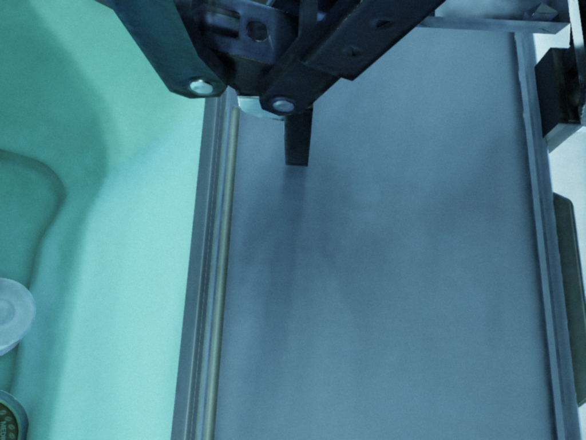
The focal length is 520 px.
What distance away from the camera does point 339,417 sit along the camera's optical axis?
0.149 metres

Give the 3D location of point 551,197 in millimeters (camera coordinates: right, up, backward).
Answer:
(65, 6, -131)

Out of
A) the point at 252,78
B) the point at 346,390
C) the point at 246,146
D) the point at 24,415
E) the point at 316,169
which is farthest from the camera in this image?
the point at 24,415

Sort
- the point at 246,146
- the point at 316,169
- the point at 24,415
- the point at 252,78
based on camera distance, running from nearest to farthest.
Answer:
the point at 252,78 < the point at 316,169 < the point at 246,146 < the point at 24,415

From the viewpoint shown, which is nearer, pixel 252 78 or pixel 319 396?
pixel 252 78

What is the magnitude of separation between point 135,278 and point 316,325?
0.098 metres

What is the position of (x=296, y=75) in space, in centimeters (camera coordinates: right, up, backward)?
(0.1, 3.0, -10.8)

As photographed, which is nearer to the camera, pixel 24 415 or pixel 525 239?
pixel 525 239

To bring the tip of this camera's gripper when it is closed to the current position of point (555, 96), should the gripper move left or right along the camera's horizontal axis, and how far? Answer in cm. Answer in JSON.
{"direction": "right", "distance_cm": 3.0}

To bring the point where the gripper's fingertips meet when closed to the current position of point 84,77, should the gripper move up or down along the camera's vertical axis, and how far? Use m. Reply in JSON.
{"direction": "up", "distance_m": 0.046}

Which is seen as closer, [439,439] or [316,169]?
[439,439]

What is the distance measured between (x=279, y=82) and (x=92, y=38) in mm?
148

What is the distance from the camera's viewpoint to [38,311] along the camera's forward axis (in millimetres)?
317

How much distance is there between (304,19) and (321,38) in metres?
0.012

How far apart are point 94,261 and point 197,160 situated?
8.8cm

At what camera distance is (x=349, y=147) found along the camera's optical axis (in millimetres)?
172

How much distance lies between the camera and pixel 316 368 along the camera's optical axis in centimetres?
15.7

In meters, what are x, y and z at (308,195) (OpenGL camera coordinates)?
(0.005, 0.008, -0.177)

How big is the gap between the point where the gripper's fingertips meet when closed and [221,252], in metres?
0.073

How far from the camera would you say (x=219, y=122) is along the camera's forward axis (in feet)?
0.700

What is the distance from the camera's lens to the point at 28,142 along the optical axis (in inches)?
12.94

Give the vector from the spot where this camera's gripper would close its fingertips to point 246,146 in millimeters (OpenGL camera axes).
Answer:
(-53, 5, -29)

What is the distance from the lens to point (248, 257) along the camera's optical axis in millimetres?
184

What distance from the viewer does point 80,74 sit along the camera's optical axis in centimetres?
25.0

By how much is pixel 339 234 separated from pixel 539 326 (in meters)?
0.064

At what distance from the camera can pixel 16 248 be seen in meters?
0.337

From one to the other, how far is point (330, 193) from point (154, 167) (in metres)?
0.105
